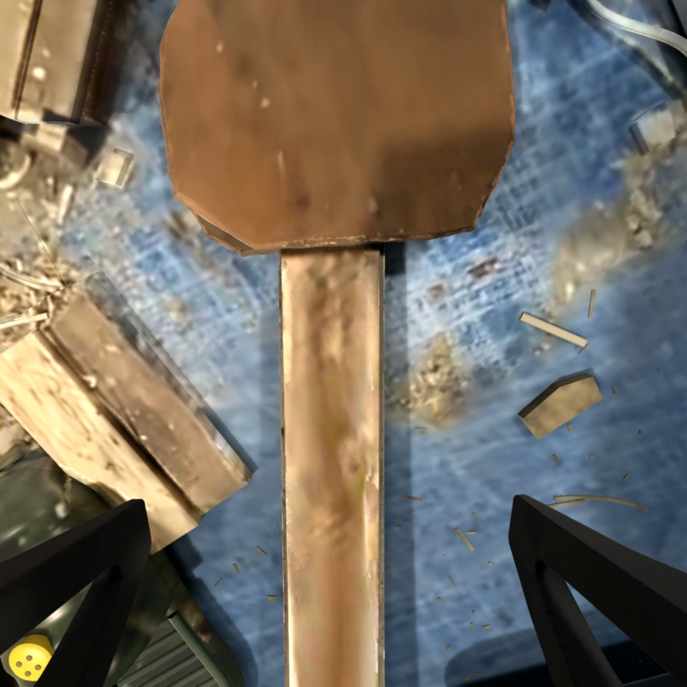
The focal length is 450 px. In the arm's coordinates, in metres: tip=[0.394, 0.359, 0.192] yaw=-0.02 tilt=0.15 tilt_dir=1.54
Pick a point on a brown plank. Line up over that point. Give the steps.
Brown plank: at (158, 392)
Spot straight below the gripper: (336, 368)
Offset right in the picture ≈ -0.125 m
Offset up in the picture ≈ -0.030 m
Picture right, in the arm's axes = (cos(yaw), sin(yaw)) = (cos(-0.02), sin(-0.02)) = (1.000, -0.020)
Picture up, in the arm's axes = (-sin(yaw), cos(yaw)) = (0.020, 1.000)
Move = offset right × picture right + offset up × picture up = -0.125 × (1.000, -0.020) + (-0.030) × (0.020, 1.000) = (-0.126, -0.028) m
Target = tip + move = (0.394, 0.359) + (-0.126, -0.028) = (0.268, 0.331) m
Distance to move = √((-0.126)² + (-0.028)²) = 0.129 m
Lined up already (within 0.02 m)? 0.129 ≥ 0.02, so no
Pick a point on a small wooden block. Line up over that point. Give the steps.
Small wooden block: at (548, 404)
Spot straight below the gripper: (336, 368)
Offset right in the picture ≈ 0.152 m
Offset up in the picture ≈ -0.041 m
Picture right, in the arm's axes = (cos(yaw), sin(yaw)) = (cos(-0.02), sin(-0.02)) = (1.000, -0.020)
Picture up, in the arm's axes = (-sin(yaw), cos(yaw)) = (0.020, 1.000)
Move = offset right × picture right + offset up × picture up = 0.152 × (1.000, -0.020) + (-0.041) × (0.020, 1.000) = (0.151, -0.044) m
Target = tip + move = (0.394, 0.359) + (0.151, -0.044) = (0.545, 0.315) m
Distance to move = √(0.151² + (-0.044)²) = 0.157 m
Lined up already (within 0.02 m)? 0.157 ≥ 0.02, so no
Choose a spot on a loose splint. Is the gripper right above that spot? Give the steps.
Loose splint: at (575, 340)
Spot straight below the gripper: (336, 368)
Offset right in the picture ≈ 0.171 m
Offset up in the picture ≈ 0.004 m
Picture right, in the arm's axes = (cos(yaw), sin(yaw)) = (cos(-0.02), sin(-0.02)) = (1.000, -0.020)
Picture up, in the arm's axes = (-sin(yaw), cos(yaw)) = (0.020, 1.000)
Move = offset right × picture right + offset up × picture up = 0.171 × (1.000, -0.020) + 0.004 × (0.020, 1.000) = (0.171, 0.001) m
Target = tip + move = (0.394, 0.359) + (0.171, 0.001) = (0.565, 0.360) m
Distance to move = √(0.171² + 0.001²) = 0.171 m
Lined up (within 0.02 m)? 0.171 ≥ 0.02, so no
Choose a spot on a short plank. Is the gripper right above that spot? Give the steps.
Short plank: at (79, 443)
Spot straight below the gripper: (336, 368)
Offset right in the picture ≈ -0.181 m
Offset up in the picture ≈ -0.064 m
Picture right, in the arm's axes = (cos(yaw), sin(yaw)) = (cos(-0.02), sin(-0.02)) = (1.000, -0.020)
Picture up, in the arm's axes = (-sin(yaw), cos(yaw)) = (0.020, 1.000)
Move = offset right × picture right + offset up × picture up = -0.181 × (1.000, -0.020) + (-0.064) × (0.020, 1.000) = (-0.182, -0.060) m
Target = tip + move = (0.394, 0.359) + (-0.182, -0.060) = (0.212, 0.299) m
Distance to move = √((-0.182)² + (-0.060)²) = 0.192 m
Lined up (within 0.02 m)? 0.192 ≥ 0.02, so no
